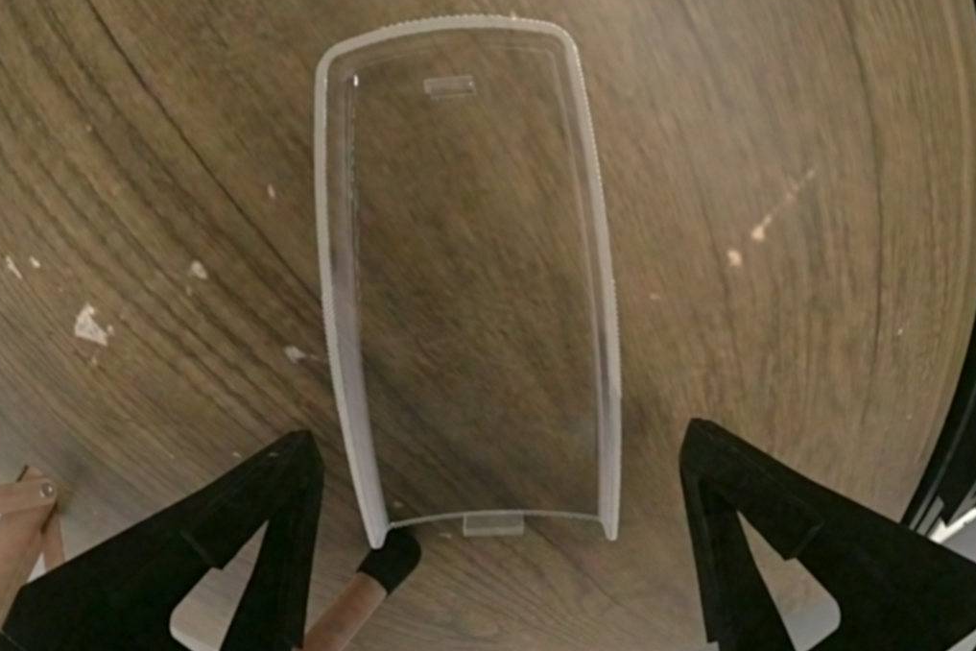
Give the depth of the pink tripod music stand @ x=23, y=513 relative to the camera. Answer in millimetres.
93

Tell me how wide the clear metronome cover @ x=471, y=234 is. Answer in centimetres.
5

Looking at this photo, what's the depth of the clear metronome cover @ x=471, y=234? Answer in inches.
3

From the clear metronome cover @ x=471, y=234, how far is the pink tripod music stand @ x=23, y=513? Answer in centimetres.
20

